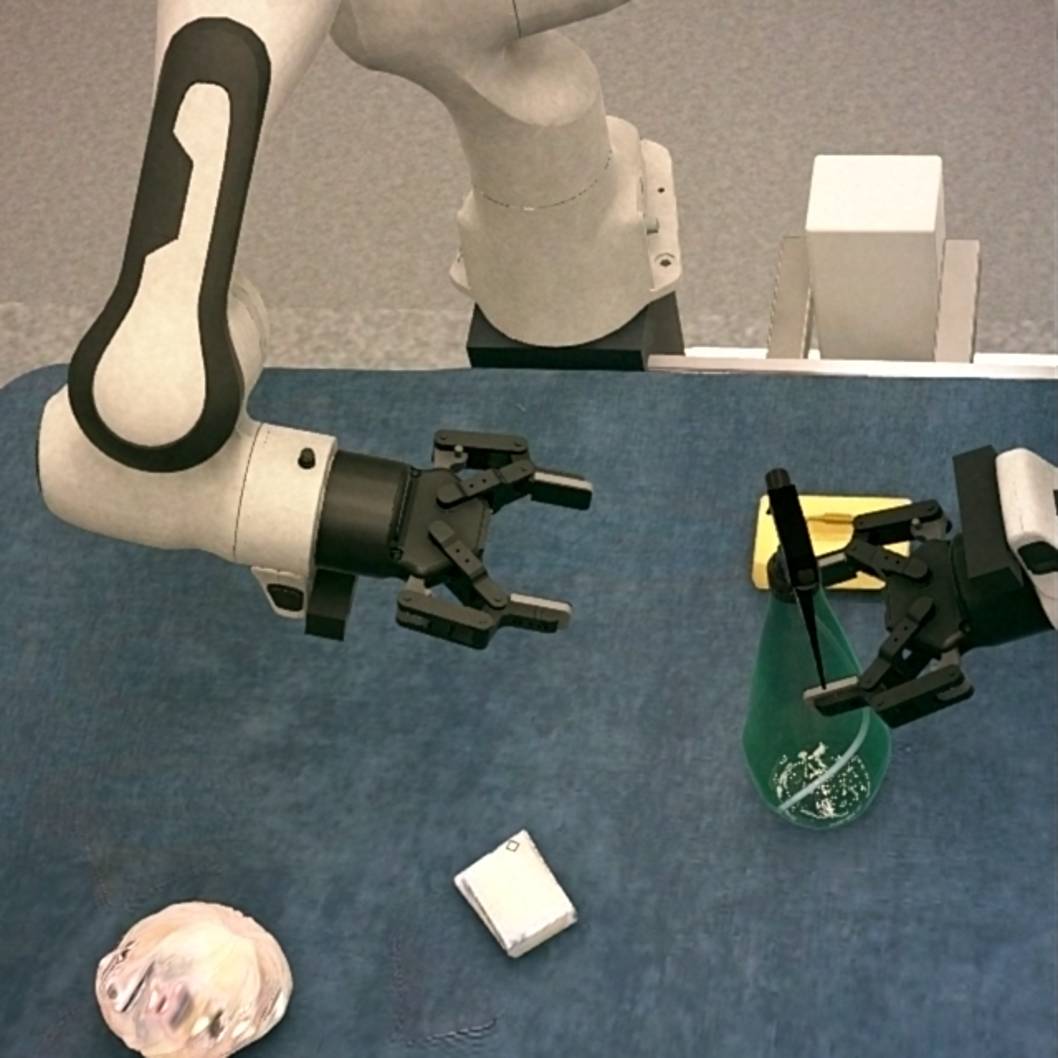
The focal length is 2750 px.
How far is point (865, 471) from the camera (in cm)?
202.7
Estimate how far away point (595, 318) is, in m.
2.133
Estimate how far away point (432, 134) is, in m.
3.367
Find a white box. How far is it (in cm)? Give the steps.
Position in the image: (518, 911)
Endpoints: (488, 854), (545, 940)
Size in pixels = sqrt((545 - 488)^2 + (940 - 854)^2) = 103 px
Physical size ≈ 7.2 cm
Distance = focal length * physical size / size in pixels = 2750 * 7.2 / 103 = 192.2 cm
